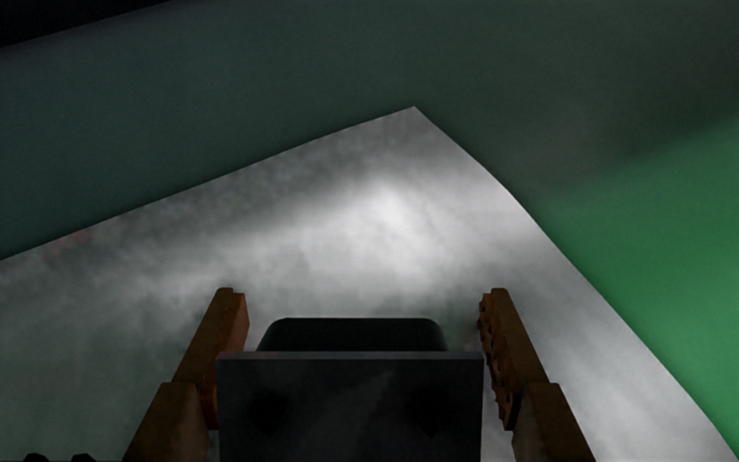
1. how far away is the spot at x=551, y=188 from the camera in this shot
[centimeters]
It's roughly 18 cm from the lens.
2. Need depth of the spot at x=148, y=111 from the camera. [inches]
I'd estimate 8 in.
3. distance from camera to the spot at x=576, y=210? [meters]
0.18 m or so.
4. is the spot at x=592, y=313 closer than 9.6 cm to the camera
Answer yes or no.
No.
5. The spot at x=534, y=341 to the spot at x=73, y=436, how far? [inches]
Approximately 5 in.
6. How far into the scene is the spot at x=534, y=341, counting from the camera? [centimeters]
Its depth is about 15 cm.
